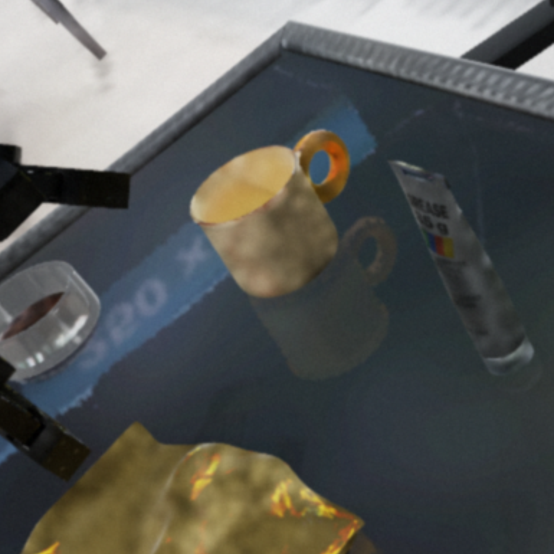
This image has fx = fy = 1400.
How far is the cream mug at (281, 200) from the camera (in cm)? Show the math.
Actual size ≈ 11.3 cm
Edge pixels: (248, 152), (327, 266)
Size in the image = √((327 − 248)² + (266 − 152)²) = 139 px
Distance = focal length × actual size / size in the image = 1400 × 11.3 / 139 = 113.8 cm
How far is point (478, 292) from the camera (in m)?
0.86
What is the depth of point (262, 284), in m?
1.08
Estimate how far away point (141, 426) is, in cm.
101.7
